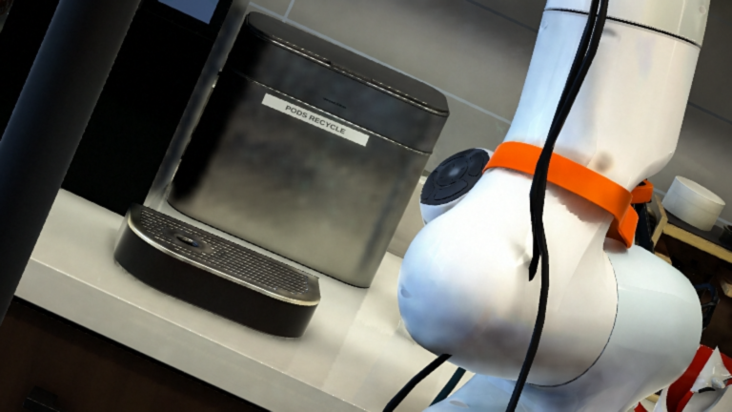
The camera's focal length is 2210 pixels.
Q: camera to pixel (17, 65) distance pls
1. 3.9 ft
2. 7.4 ft
A: 2
Q: How far are pixel (315, 283) and the drip tray seen at (200, 260) from each other?
1. 1.0 ft
2. 0.5 ft
A: 2
Q: Estimate the distance between the camera and the drip tray seen at (200, 260).
1. 6.8 ft
2. 13.0 ft
3. 3.6 ft
A: 1
Q: Camera distance of the metallic pod box seen at (316, 107)?
1. 3.6 ft
2. 16.6 ft
3. 7.7 ft
A: 3
Q: Determine whether pixel (32, 296) or pixel (219, 172) is closer to the camera.
1. pixel (219, 172)
2. pixel (32, 296)
A: 2
Q: From this vantage point, how far off is pixel (416, 371)?
1. 12.4 ft
2. 21.1 ft
3. 7.2 ft
4. 4.3 ft
A: 3
